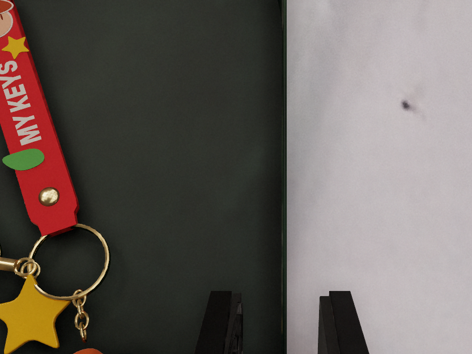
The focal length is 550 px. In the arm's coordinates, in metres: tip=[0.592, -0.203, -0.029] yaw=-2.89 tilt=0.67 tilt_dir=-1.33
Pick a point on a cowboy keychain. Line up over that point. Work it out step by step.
Cowboy keychain: at (11, 73)
Spot straight below the gripper: (279, 336)
Offset right in the image: about -0.106 m
Offset up in the image: about 0.099 m
Image right, in the arm's axes = (cos(yaw), sin(yaw)) = (cos(-2.89), sin(-2.89)) = (-0.969, -0.249)
Image up, in the arm's axes = (-sin(yaw), cos(yaw)) = (0.249, -0.969)
Move = offset right * image right + offset up * image up = -0.106 * (-0.969, -0.249) + 0.099 * (0.249, -0.969) = (0.127, -0.070) m
Target = tip + move = (0.592, -0.203) + (0.127, -0.070) = (0.719, -0.273) m
Distance to move = sqrt(0.127^2 + (-0.070)^2) = 0.145 m
Lined up already (within 0.02 m)? 0.145 >= 0.02, so no
